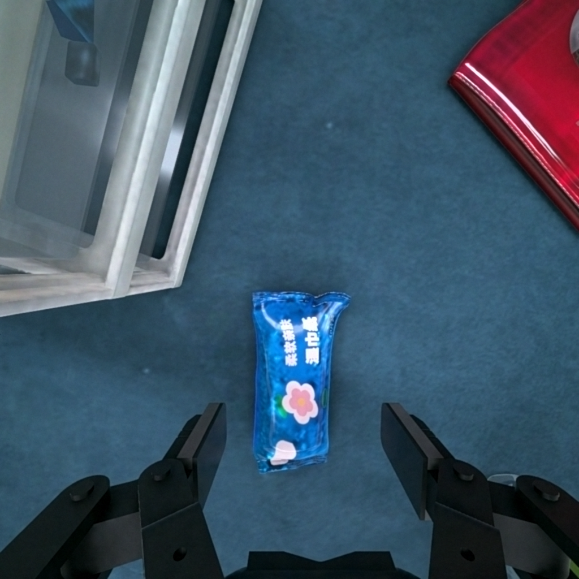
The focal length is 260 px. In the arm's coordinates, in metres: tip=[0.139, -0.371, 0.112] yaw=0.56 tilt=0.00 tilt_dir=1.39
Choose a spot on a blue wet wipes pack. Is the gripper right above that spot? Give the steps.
Blue wet wipes pack: pixel (293, 315)
Where the gripper would land: (299, 381)
Offset right in the picture ≈ -0.004 m
Offset up in the picture ≈ 0.040 m
Picture right, in the arm's axes = (cos(yaw), sin(yaw)) = (cos(0.56), sin(0.56)) = (0.847, 0.531)
Picture up, in the arm's axes = (-sin(yaw), cos(yaw)) = (-0.531, 0.847)
Move = offset right · picture right + offset up · picture up = -0.004 · (0.847, 0.531) + 0.040 · (-0.531, 0.847) = (-0.025, 0.032) m
Goal = tip + move = (0.139, -0.371) + (-0.025, 0.032) = (0.114, -0.339) m
Length of the move = √((-0.025)² + 0.032²) = 0.041 m
Lined up (within 0.02 m)? 0.041 ≥ 0.02, so no
